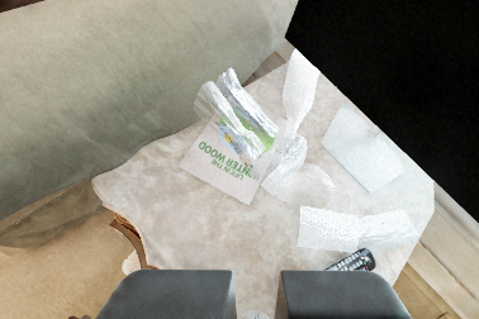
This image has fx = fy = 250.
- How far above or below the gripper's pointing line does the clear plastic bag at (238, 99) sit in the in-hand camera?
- 3.3 in up
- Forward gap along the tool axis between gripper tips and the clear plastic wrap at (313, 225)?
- 12.7 in
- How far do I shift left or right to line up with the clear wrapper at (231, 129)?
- 1.9 in left
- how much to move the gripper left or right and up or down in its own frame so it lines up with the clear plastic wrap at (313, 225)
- 4.3 in right; 5.9 in down
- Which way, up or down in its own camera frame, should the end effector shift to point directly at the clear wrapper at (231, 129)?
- up
